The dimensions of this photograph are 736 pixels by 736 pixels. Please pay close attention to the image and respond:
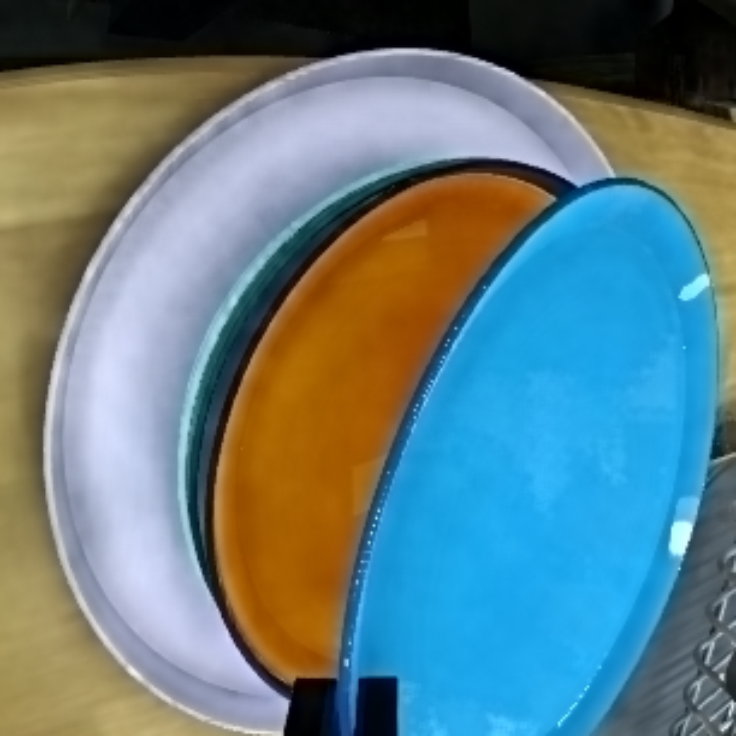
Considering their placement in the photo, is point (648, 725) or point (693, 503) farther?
point (648, 725)

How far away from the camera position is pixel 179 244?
178 mm

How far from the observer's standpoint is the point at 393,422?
198 millimetres

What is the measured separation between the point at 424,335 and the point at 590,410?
56 millimetres

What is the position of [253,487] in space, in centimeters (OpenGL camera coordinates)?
(-3.0, -3.0, -17.4)

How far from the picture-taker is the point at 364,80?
196 mm

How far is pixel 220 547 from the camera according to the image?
16.3cm

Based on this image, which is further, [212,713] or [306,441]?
[212,713]

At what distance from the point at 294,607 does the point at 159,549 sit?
45 mm

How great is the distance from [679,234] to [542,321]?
6.3 centimetres

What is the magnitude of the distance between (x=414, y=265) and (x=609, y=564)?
10.6cm

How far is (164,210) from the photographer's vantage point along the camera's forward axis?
0.174m

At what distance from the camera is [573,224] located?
137 mm

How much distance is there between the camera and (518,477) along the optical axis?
0.469 feet

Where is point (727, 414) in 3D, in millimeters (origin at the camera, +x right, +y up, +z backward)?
(206, -22, -357)

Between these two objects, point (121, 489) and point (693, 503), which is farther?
point (693, 503)

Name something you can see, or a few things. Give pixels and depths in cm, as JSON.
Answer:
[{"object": "dish rack", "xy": [734, 662], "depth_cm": 27.9}, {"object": "bright blue plate", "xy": [561, 347], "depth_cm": 14.6}]

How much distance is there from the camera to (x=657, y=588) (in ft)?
0.729
